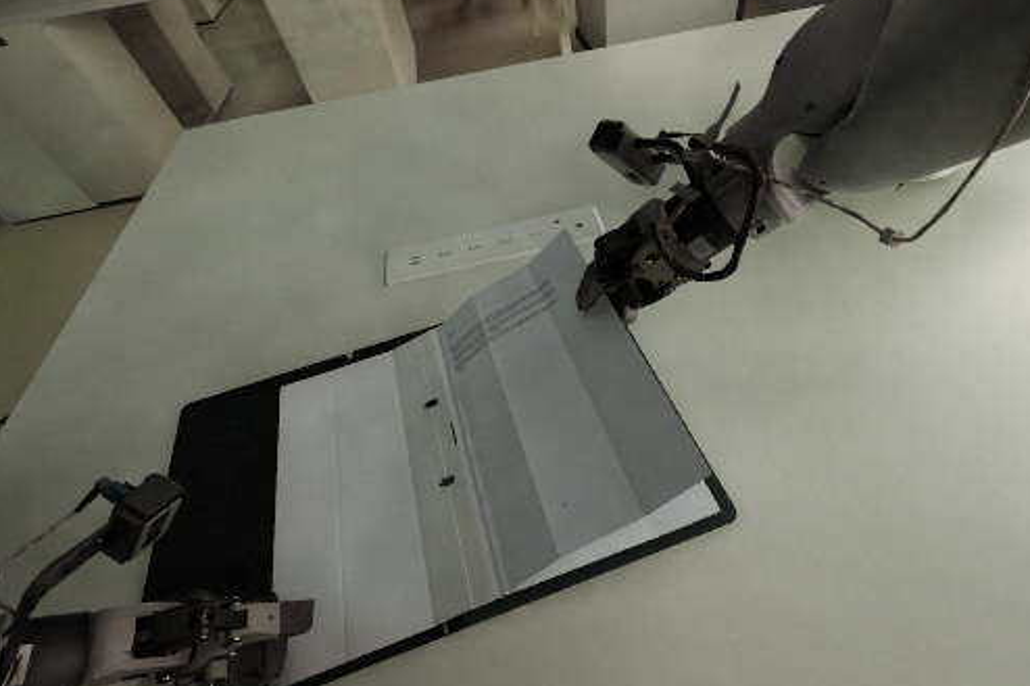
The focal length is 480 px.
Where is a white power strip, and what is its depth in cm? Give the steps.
Pixel: (580, 219)
Edges: (383, 269), (600, 221)
Size in pixels = √((600 − 383)² + (269 − 221)²) = 222 px
Physical size ≈ 29.8 cm
Distance from the camera = focal length × physical size ÷ size in pixels = 480 × 29.8 ÷ 222 = 64.4 cm
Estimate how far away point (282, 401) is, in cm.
52.2
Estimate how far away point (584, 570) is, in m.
0.381
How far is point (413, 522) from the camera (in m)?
0.420
